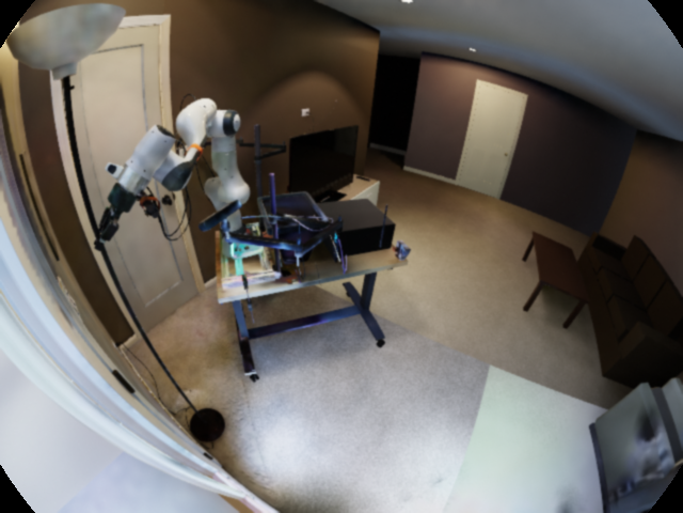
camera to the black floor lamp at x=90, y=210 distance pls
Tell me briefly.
From the viewpoint of this photo, the black floor lamp at x=90, y=210 is 0.46 m away.

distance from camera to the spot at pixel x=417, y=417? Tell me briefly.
The range from the camera to the spot at pixel x=417, y=417 is 1.44 m.

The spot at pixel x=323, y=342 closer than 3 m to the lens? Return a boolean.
true

